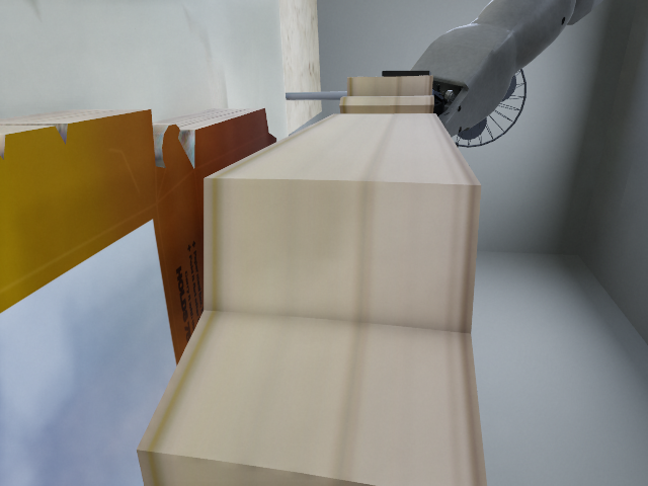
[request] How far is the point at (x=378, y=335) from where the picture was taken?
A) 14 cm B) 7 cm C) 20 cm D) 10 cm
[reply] B
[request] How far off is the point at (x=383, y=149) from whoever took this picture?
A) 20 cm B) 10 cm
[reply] B
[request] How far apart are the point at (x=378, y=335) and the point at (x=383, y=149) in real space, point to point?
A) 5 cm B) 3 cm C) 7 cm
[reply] A
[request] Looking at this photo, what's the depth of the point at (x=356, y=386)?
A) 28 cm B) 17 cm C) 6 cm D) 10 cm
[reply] C
